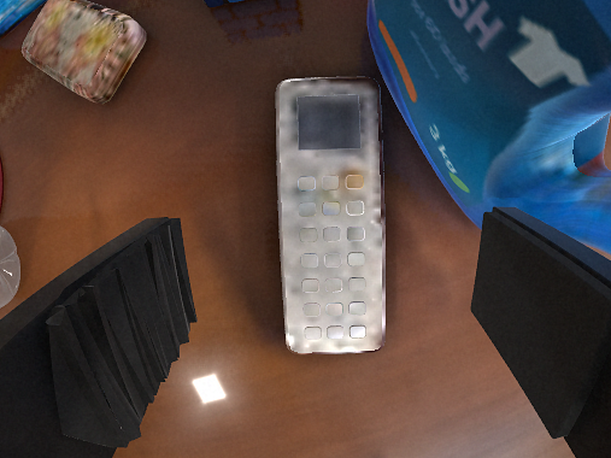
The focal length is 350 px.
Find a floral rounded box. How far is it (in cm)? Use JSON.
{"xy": [99, 45], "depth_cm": 13.9}
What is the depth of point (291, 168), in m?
0.156
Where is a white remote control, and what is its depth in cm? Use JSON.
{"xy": [311, 225], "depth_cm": 16.1}
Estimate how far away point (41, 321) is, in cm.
3.4
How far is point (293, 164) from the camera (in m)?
0.156
